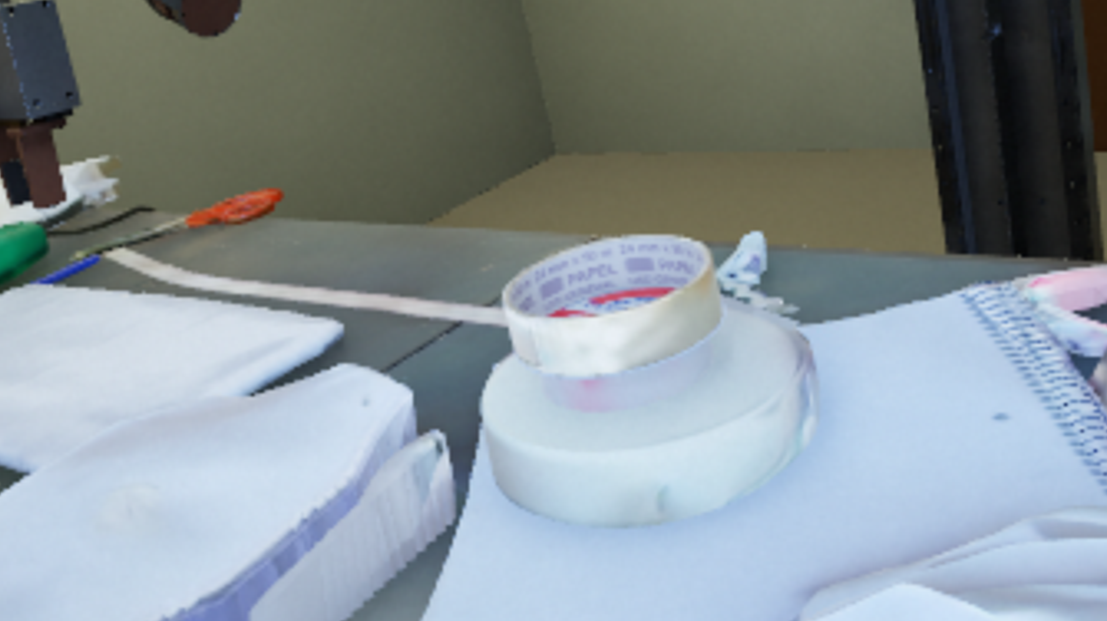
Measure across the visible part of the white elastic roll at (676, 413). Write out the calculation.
Real size: about 12.3 cm
Edges: (489, 464), (816, 376)
Apparent size = sqrt((816 - 489)^2 + (464 - 376)^2) = 339 px
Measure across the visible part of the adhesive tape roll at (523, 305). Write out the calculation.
Real size: about 7.6 cm
Edges: (509, 326), (716, 285)
Apparent size = sqrt((716 - 509)^2 + (326 - 285)^2) = 211 px
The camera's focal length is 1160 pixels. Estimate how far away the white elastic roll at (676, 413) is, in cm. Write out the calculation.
Depth = focal length * real size / apparent size = 1160 * 12.3 / 339 = 42.1 cm
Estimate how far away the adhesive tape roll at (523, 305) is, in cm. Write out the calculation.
Depth = focal length * real size / apparent size = 1160 * 7.6 / 211 = 41.8 cm
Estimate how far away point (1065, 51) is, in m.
1.071
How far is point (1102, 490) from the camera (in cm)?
34.7
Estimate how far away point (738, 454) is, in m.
0.393
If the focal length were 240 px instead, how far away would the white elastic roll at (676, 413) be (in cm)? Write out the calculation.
Depth = focal length * real size / apparent size = 240 * 12.3 / 339 = 8.7 cm
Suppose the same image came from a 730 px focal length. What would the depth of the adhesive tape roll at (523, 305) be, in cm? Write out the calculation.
Depth = focal length * real size / apparent size = 730 * 7.6 / 211 = 26.3 cm
